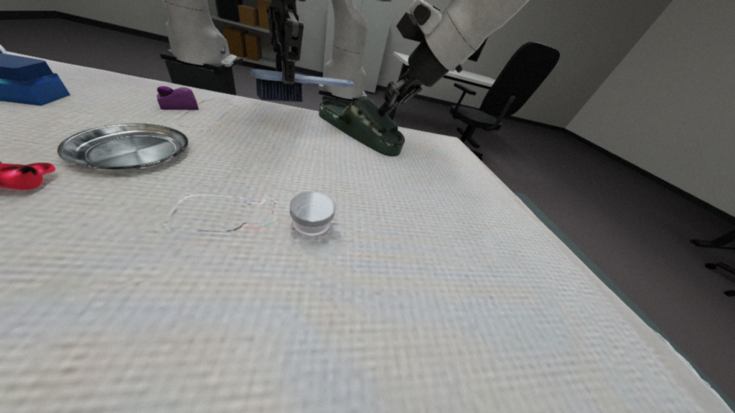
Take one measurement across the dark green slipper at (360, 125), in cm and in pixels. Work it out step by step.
Real size ≈ 10.0 cm
Endpoints: (353, 138), (374, 103)
Size in the image = √((374 - 353)² + (138 - 103)²) = 41 px
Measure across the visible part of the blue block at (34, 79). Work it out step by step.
Real size ≈ 8.2 cm
Endpoints: (31, 104), (37, 58)
Size in the image = √((37 - 31)² + (104 - 58)²) = 46 px
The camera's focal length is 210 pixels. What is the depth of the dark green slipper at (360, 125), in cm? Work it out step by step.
Distance = focal length × real size / size in the image = 210 × 10.0 / 41 = 51.2 cm
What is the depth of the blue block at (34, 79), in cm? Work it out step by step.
Distance = focal length × real size / size in the image = 210 × 8.2 / 46 = 37.4 cm
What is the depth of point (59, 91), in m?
0.40
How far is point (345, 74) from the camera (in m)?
0.74
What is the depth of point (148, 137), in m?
0.37
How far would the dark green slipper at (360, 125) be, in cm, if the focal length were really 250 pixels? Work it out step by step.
Distance = focal length × real size / size in the image = 250 × 10.0 / 41 = 61.0 cm
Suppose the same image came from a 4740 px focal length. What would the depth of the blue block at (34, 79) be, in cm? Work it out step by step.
Distance = focal length × real size / size in the image = 4740 × 8.2 / 46 = 845.0 cm
